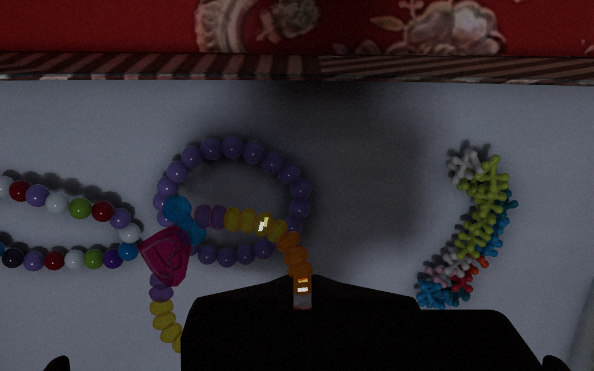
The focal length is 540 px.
finger-to-multicolour knobbly bracelet seen at column 462, row 174 gap (cm) = 9.1
finger alignment to the purple bead bracelet seen at column 172, row 185 (cm; use signs: + is right and up) = (-5.6, 2.6)
distance, fingertips to the multicolour round bead bracelet seen at column 36, row 197 (cm) = 12.2
fingers to the purple bead bracelet seen at column 172, row 185 forward along the approach axis (cm) = 4.8
